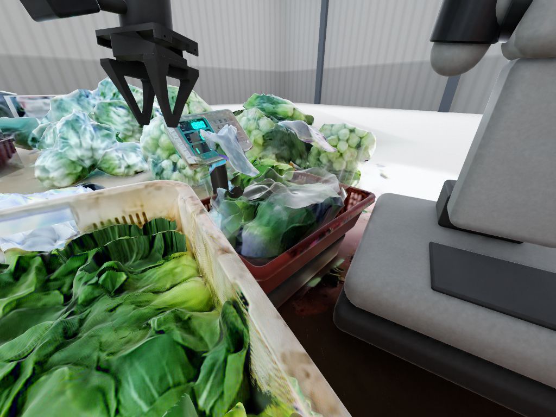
Of the bok choy at x=177, y=266 and the surface at x=151, y=411, nearest the camera position is the surface at x=151, y=411.
The surface at x=12, y=317 is at a depth of 29.0 centimetres.
The depth of the surface at x=415, y=259 exceeds that of the surface at x=114, y=63 by 17.4 centimetres.
Taking depth into account, the bok choy at x=177, y=266 and the cream bin at x=121, y=205 are 16.0 centimetres apart.
As far as I can tell, the cream bin at x=121, y=205 is 40.9 centimetres from the camera.
